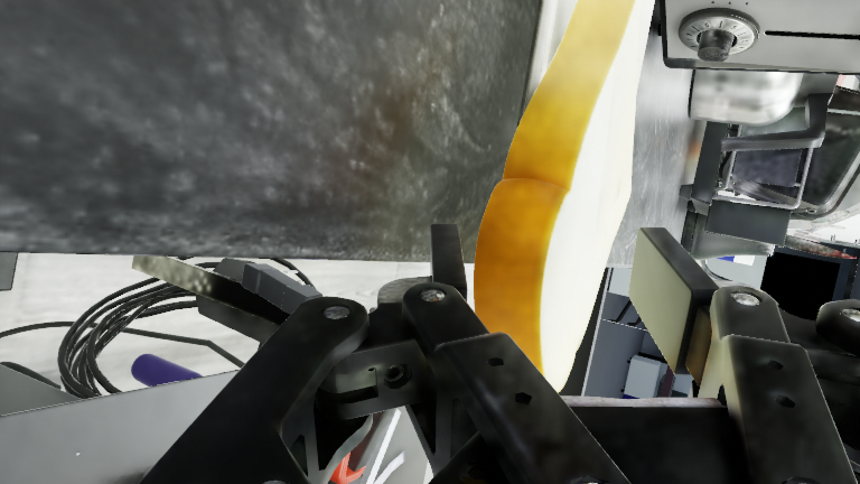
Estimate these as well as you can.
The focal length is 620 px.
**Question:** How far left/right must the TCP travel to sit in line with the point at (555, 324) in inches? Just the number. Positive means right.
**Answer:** 0.3

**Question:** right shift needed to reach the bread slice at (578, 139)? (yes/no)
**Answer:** yes

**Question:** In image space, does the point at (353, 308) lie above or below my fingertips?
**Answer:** below

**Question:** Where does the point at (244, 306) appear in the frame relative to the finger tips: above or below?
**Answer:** below

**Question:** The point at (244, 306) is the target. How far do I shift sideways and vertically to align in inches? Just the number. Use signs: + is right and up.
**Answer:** -6.2, -5.6

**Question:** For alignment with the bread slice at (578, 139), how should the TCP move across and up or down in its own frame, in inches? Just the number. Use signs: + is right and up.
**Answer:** 0.5, 1.0

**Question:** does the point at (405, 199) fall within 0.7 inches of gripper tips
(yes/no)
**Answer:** no

